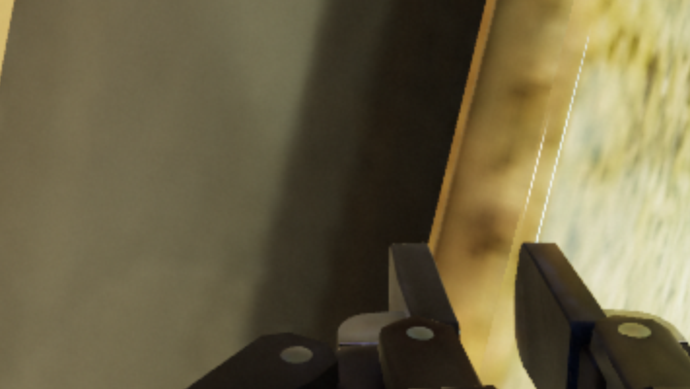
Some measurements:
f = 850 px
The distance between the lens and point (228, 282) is 41.5 centimeters.
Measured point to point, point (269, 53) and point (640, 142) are 17.2 centimeters apart.
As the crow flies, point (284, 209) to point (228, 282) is 4.7 centimeters.
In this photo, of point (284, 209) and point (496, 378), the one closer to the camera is point (496, 378).
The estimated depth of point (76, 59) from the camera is 32.1 centimeters.
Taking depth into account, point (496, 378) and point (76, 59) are 19.1 centimeters apart.
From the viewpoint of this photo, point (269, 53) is 39.7 centimeters away.
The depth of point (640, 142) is 32.4 centimeters.
